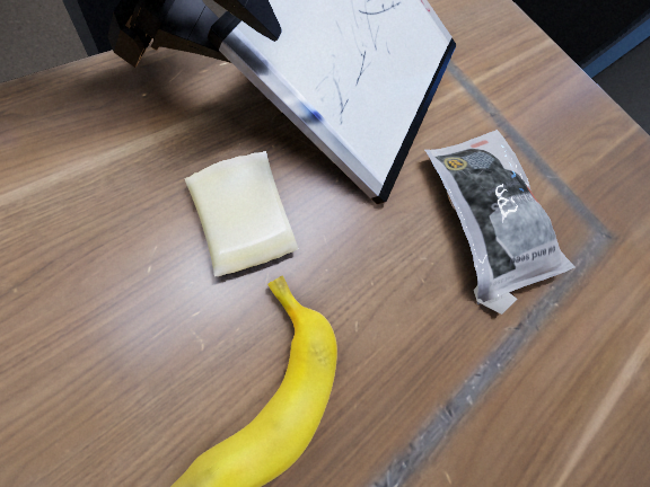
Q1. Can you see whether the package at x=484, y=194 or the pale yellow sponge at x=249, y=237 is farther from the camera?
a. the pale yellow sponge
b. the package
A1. b

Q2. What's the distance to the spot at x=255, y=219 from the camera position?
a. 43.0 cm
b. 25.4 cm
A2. b

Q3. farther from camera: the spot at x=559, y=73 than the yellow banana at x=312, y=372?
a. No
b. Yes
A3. b

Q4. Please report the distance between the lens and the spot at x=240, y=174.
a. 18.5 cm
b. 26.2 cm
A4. b

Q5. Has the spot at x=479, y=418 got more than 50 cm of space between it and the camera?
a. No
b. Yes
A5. a

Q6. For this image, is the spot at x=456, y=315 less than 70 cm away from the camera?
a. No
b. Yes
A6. b

